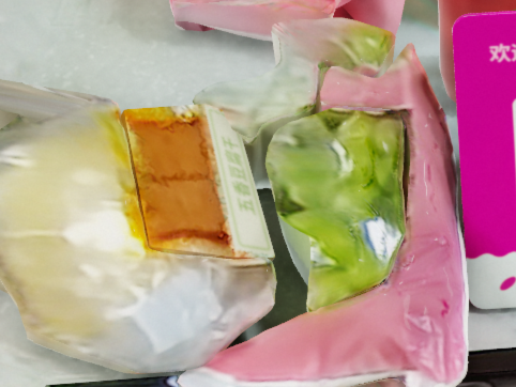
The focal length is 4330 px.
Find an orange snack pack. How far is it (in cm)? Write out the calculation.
Location: (216, 195)
Edges: (179, 105), (212, 256)
Apparent size = √((212 - 179)² + (256 - 105)²) = 155 px
True size ≈ 8.3 cm
Depth = focal length × true size / apparent size = 4330 × 8.3 / 155 = 231.9 cm
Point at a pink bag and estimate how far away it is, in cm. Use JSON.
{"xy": [426, 312], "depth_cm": 218.2}
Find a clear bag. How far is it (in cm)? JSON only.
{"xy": [137, 325], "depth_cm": 218.6}
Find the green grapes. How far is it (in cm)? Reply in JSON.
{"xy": [289, 142], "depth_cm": 220.0}
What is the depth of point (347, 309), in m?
2.172
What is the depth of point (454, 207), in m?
2.212
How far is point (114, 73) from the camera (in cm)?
232.3
